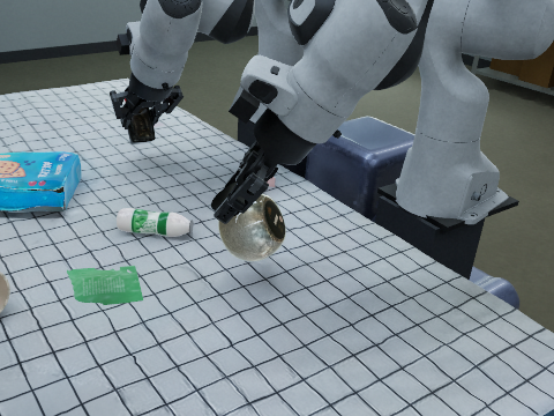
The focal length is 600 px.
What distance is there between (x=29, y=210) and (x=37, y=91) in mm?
661

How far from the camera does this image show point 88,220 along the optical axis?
97.6 centimetres

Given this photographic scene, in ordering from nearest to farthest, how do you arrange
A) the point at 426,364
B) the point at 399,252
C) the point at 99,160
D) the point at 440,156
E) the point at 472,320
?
the point at 426,364 → the point at 472,320 → the point at 399,252 → the point at 440,156 → the point at 99,160

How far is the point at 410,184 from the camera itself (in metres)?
1.077

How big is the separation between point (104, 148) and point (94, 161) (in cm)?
6.8

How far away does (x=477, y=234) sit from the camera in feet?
3.698

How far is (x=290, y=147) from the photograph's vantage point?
2.350 feet

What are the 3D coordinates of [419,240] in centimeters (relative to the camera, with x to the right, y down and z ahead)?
(25.5, 5.9, 107.6)

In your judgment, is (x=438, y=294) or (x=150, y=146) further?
(x=150, y=146)

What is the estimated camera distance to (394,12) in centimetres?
62.3

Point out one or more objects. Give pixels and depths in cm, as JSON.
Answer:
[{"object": "blue cracker box", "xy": [9, 177], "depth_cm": 99.0}, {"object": "flat green packet", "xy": [103, 282], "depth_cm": 82.7}, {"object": "clear jar", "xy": [259, 244], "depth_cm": 79.6}]

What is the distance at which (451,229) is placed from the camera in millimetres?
1038

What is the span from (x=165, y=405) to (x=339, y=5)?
47.3 cm

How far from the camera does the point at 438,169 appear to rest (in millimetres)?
1033

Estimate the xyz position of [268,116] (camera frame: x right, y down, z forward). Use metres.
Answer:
(-0.010, -0.110, 0.719)

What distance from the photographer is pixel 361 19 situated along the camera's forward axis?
2.046ft

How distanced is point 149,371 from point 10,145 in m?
0.744

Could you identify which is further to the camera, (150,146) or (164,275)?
(150,146)
